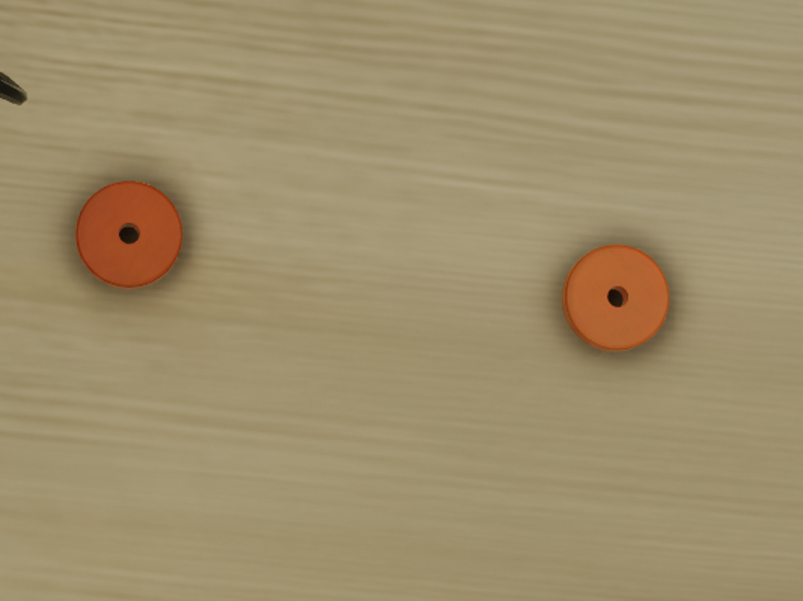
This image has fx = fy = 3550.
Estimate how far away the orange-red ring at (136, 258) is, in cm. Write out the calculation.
True size: about 3.7 cm
Opposite edges: (128, 181), (128, 289)
Size in pixels = 289 - 181 = 108 px
Depth = focal length * true size / size in pixels = 3550 * 3.7 / 108 = 121.6 cm
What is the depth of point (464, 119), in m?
1.248
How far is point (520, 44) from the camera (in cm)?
125.2
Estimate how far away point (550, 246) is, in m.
1.246
